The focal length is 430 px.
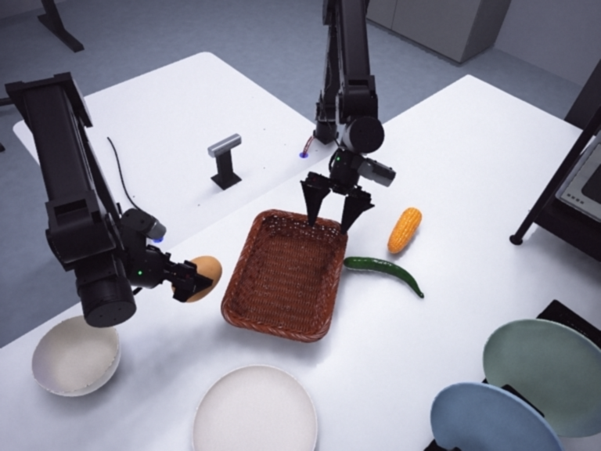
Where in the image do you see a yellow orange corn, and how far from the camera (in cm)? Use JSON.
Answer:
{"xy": [398, 234], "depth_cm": 95.7}

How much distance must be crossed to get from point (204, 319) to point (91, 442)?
27.0cm

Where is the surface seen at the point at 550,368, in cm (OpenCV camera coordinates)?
(40.4, 23.1, 70.0)

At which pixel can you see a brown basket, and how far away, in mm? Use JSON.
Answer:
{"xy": [302, 319], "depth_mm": 848}

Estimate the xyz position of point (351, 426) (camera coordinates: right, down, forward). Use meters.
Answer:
(0.087, 0.342, 0.737)

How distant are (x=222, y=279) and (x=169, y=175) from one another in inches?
14.78

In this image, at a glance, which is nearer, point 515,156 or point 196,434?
point 196,434

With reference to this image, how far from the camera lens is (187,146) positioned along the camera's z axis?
1.217 meters

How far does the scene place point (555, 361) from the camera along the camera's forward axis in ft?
2.271

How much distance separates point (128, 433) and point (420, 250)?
68.1 cm

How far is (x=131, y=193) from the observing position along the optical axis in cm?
109.4

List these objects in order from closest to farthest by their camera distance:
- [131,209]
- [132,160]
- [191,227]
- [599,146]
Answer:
[131,209] → [599,146] → [191,227] → [132,160]

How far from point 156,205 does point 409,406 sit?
729 millimetres

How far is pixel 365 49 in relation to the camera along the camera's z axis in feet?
2.685

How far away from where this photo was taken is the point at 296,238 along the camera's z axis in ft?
3.189

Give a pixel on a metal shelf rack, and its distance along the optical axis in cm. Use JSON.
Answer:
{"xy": [583, 236], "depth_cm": 87.7}

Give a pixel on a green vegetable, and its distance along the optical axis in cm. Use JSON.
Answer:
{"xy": [353, 263], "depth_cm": 91.9}

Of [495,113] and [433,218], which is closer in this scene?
[433,218]

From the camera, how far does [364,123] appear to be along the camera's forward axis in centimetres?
73.9

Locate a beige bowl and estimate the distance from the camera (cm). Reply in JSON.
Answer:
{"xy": [72, 360], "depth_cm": 78.8}

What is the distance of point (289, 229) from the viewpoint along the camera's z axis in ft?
3.158

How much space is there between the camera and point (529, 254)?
986 millimetres
